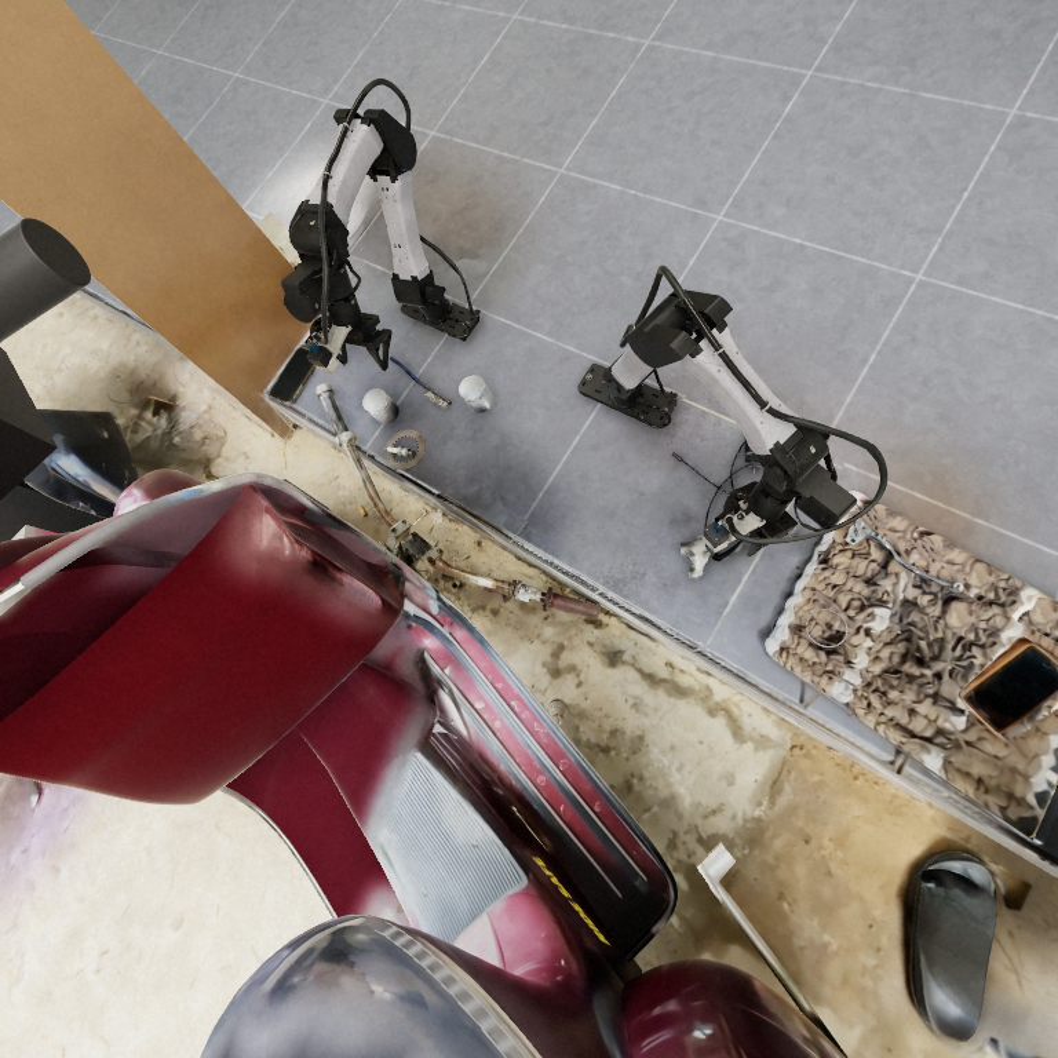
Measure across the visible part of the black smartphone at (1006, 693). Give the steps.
True span: about 14.2 cm
Opposite edges: (981, 717), (1049, 654)
Apparent span = sqrt((1049 - 981)^2 + (717 - 654)^2) = 93 px
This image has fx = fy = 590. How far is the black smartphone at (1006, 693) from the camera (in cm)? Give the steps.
Depth = focal length * true span / apparent span = 590 * 14.2 / 93 = 90.1 cm
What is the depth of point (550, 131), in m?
1.497
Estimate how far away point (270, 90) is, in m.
1.834
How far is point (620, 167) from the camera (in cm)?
140.9
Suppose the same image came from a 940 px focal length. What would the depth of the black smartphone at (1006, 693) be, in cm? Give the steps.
Depth = focal length * true span / apparent span = 940 * 14.2 / 93 = 143.5 cm
